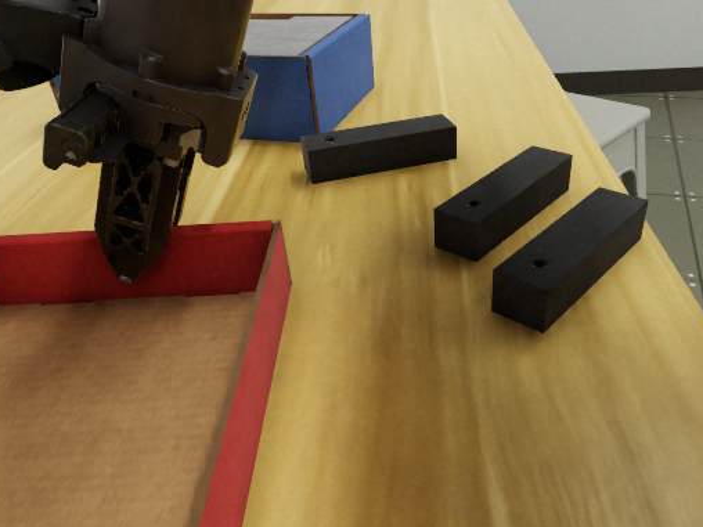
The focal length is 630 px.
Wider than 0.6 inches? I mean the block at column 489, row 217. yes
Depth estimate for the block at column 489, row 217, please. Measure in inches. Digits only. 11.9
